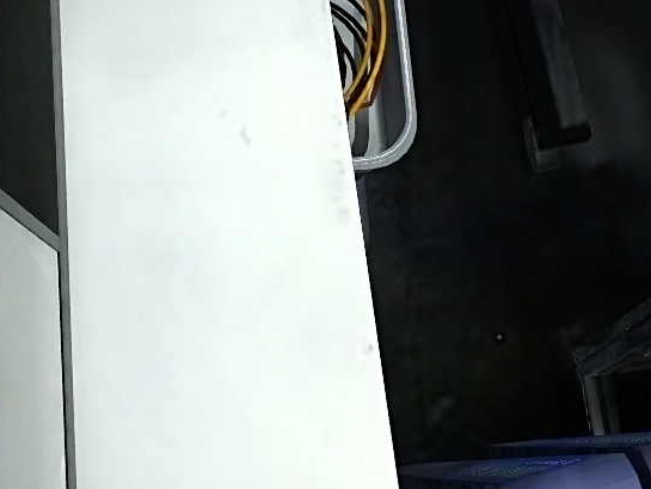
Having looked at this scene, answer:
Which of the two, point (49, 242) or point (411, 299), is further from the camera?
point (411, 299)

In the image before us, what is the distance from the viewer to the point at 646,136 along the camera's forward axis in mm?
2184

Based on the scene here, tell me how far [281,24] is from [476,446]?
957 mm

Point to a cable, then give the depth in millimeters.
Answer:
[358, 90], 1574 millimeters

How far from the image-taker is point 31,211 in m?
1.217

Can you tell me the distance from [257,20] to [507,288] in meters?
0.926

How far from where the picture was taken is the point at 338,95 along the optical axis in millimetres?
1307

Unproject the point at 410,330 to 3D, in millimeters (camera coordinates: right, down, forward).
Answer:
(117, 119, 2152)

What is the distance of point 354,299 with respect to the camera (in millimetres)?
1278

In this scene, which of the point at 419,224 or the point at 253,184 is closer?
the point at 253,184

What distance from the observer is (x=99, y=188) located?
4.269 ft

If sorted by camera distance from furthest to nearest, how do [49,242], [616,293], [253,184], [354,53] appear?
[616,293], [354,53], [253,184], [49,242]

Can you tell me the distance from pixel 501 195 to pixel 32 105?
1.061m

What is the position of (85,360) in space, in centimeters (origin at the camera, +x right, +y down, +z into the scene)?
(-19.6, 9.5, 127.8)

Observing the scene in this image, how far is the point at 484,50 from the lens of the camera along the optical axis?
7.264 ft

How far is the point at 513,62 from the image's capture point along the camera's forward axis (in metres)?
2.209

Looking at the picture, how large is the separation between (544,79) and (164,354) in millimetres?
954

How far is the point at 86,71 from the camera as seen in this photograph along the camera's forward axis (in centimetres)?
131.8
